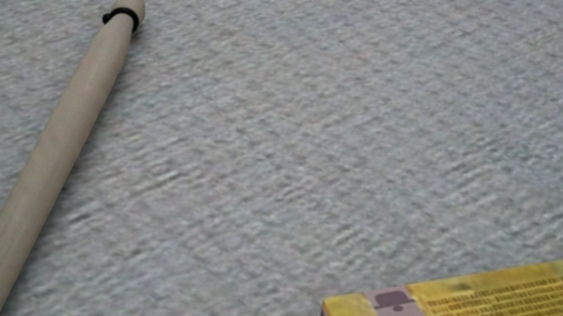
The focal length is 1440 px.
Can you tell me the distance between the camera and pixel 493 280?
1.515ft

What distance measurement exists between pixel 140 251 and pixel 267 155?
7.5 centimetres

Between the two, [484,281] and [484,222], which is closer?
[484,281]

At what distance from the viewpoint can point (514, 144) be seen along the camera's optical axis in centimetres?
56.4

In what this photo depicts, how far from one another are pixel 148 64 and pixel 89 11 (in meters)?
0.043

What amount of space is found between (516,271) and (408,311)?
45 mm

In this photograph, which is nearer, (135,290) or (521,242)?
(135,290)

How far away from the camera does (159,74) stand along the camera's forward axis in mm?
567

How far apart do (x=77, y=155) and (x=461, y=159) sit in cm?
14.8

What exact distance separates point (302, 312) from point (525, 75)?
0.187 m

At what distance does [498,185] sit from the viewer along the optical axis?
1.774 feet

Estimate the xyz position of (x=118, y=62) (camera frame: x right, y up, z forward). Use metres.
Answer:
(-0.062, 0.036, 0.548)

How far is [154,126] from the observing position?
0.539m

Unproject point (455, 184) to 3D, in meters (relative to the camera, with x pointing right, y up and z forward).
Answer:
(0.065, -0.010, 0.537)

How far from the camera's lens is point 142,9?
580mm

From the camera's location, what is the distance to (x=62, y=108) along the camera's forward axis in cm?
51.2

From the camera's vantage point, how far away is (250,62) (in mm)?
583

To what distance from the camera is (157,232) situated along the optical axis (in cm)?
49.1

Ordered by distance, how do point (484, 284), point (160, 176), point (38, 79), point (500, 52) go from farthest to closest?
point (500, 52) > point (38, 79) > point (160, 176) > point (484, 284)

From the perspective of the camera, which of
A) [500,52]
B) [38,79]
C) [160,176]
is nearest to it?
[160,176]

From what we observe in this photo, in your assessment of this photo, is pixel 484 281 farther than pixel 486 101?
No

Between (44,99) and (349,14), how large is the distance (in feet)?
0.489

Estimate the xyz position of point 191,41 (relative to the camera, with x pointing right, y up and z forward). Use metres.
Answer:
(-0.037, 0.047, 0.589)
